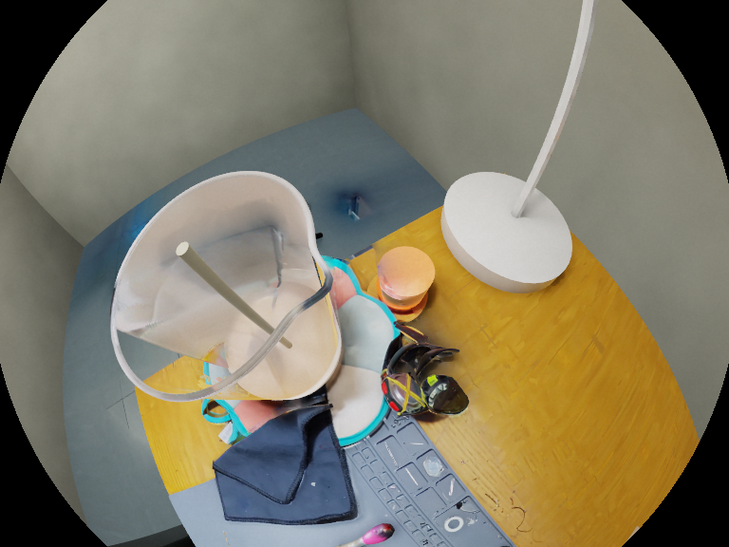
point column 482, row 507 or point column 497, row 95 in front ... point column 482, row 507
the dark blue cleaning cloth at column 268, row 494 distance from viewpoint (cm) ... 16
the black watch at column 456, row 400 z-depth (cm) ... 18
extra depth of the desk lamp at column 513, row 230 over the orange lidded tub at column 403, row 268 (cm) ... 4
nearer item, point column 256, row 303 vs the long thin rod at column 212, row 278 ... long thin rod at column 212, row 278
